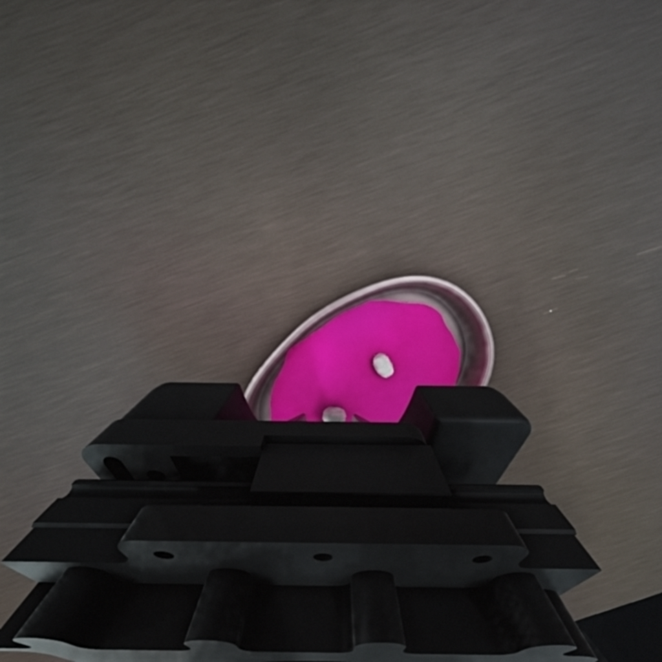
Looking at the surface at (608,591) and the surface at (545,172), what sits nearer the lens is the surface at (545,172).
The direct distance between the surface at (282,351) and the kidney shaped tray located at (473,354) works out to 14.6 cm.
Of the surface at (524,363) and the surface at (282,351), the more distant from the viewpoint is the surface at (524,363).
